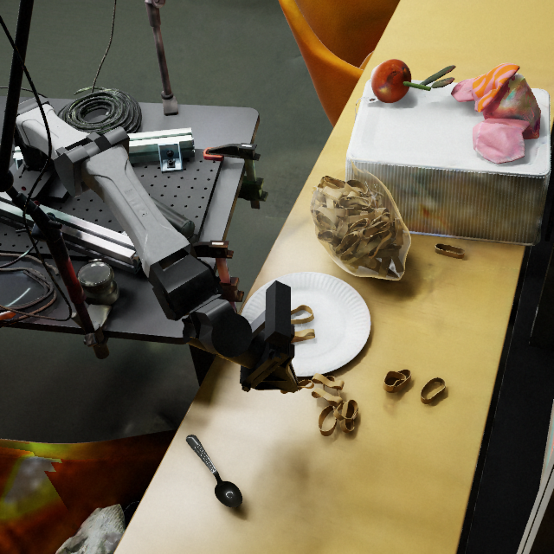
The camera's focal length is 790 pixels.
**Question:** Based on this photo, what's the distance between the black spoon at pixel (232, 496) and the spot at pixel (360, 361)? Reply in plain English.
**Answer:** ~1.0 feet

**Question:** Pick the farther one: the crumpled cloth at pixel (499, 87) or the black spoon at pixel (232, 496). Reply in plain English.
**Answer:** The crumpled cloth is the more distant one.

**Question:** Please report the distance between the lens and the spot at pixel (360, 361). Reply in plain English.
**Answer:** Somewhere near 4.3 feet.

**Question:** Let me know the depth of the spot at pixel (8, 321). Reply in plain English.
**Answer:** The camera is 4.1 feet from the spot at pixel (8, 321).

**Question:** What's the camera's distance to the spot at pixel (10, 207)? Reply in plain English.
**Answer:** Approximately 4.5 feet.

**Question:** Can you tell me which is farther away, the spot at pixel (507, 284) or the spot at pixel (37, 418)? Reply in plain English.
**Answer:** Farther: the spot at pixel (37, 418)

